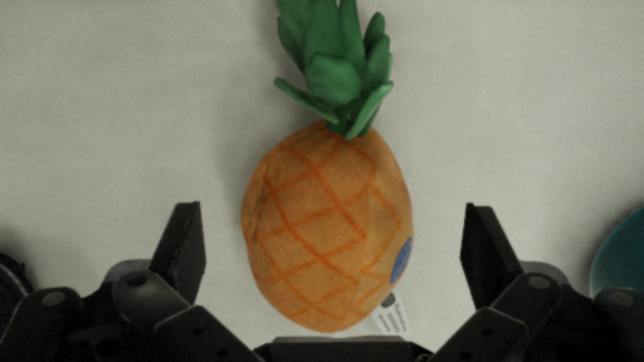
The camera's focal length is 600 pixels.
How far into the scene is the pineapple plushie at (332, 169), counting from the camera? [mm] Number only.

252

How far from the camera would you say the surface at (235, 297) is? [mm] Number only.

365

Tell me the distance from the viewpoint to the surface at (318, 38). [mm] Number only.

245

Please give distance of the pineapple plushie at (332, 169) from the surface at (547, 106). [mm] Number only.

129

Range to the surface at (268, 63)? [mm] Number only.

299

